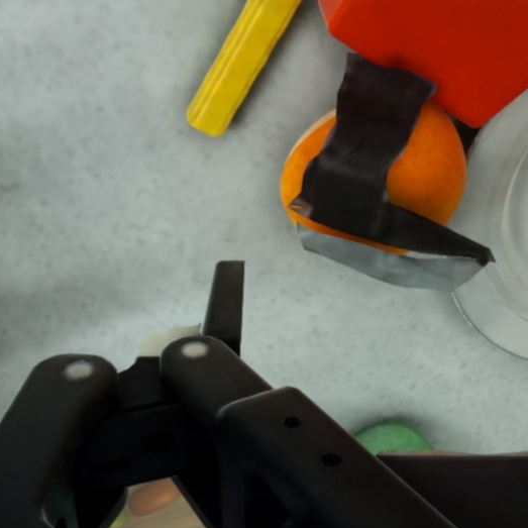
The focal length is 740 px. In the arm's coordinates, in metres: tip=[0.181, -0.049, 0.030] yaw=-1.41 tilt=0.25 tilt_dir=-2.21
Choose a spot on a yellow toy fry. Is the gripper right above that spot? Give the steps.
Yellow toy fry: at (239, 58)
Where the gripper would land: (353, 198)
Gap right in the picture ≈ -0.027 m
Gap up in the picture ≈ 0.030 m
Picture right, in the arm's axes = (cos(yaw), sin(yaw)) = (cos(-1.41), sin(-1.41)) = (0.160, -0.987)
Picture up, in the arm's axes = (-sin(yaw), cos(yaw)) = (0.987, 0.160)
Move = gap right × picture right + gap up × picture up = -0.027 × (0.160, -0.987) + 0.030 × (0.987, 0.160) = (0.025, 0.031) m
New position = tip + move = (0.181, -0.049) + (0.025, 0.031) = (0.206, -0.018) m
Distance to move = √(0.025² + 0.031²) = 0.040 m
Lined up (within 0.02 m)? 0.040 ≥ 0.02, so no
